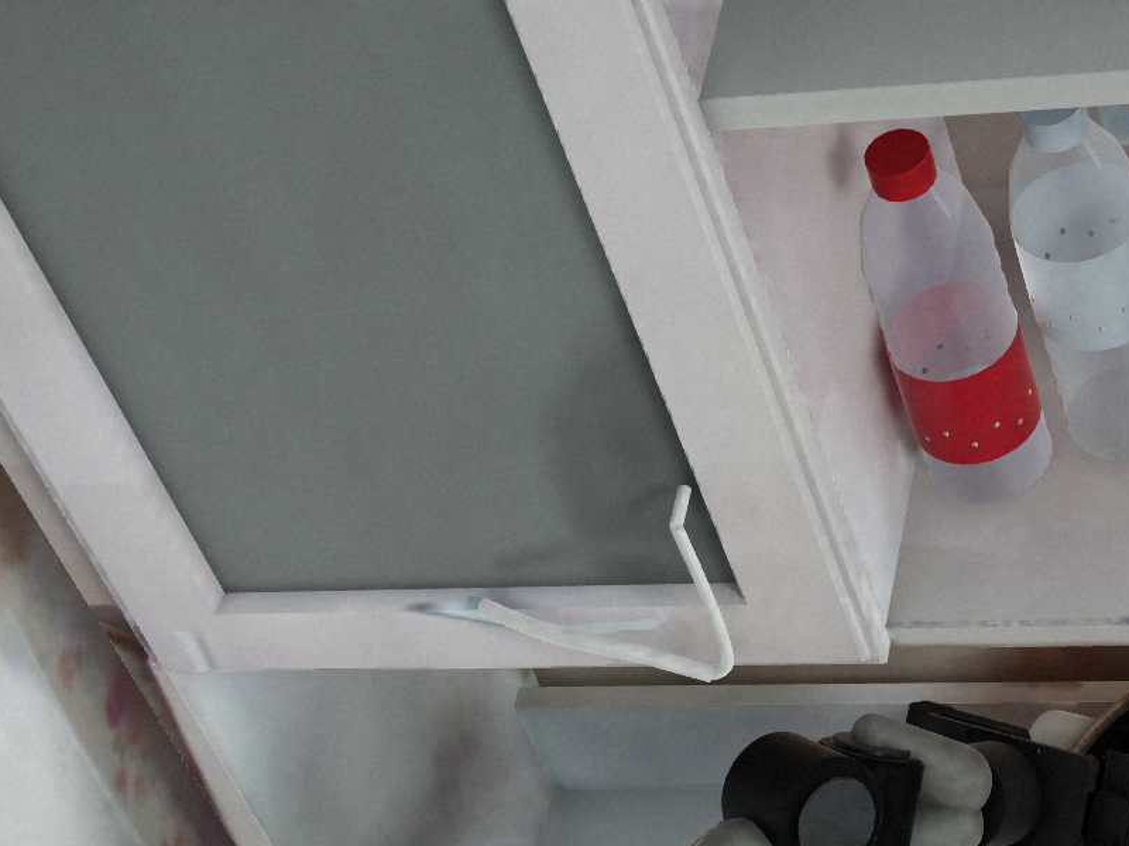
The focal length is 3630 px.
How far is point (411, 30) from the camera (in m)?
1.455
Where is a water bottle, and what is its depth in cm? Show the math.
Pixel: (977, 411)
Edge pixels: (889, 358), (1018, 318)
Size in pixels = sqrt((1018 - 889)^2 + (358 - 318)^2) = 135 px
True size ≈ 6.3 cm
Distance from the camera = focal length * true size / size in pixels = 3630 * 6.3 / 135 = 169.4 cm
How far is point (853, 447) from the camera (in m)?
1.675
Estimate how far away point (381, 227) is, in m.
1.553
